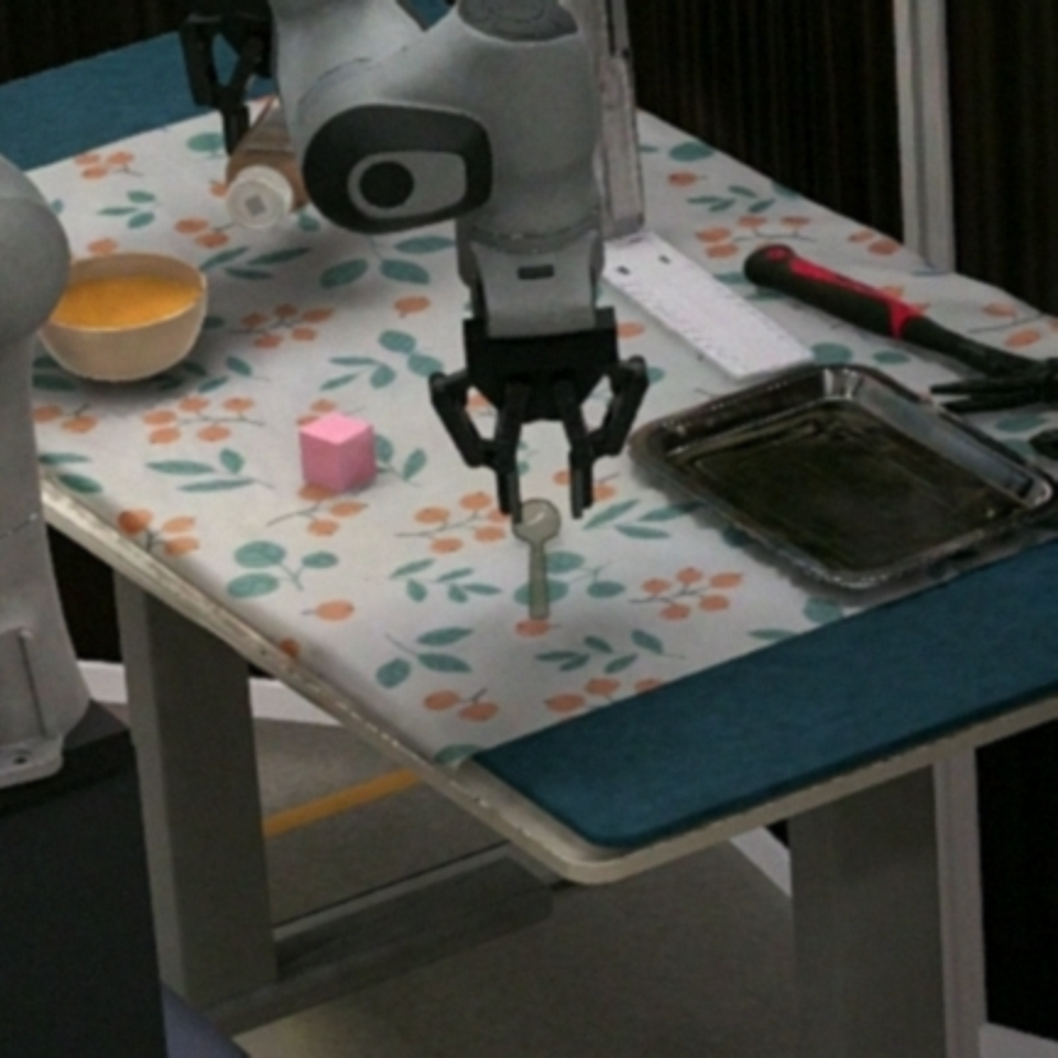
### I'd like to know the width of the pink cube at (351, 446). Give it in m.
0.05 m

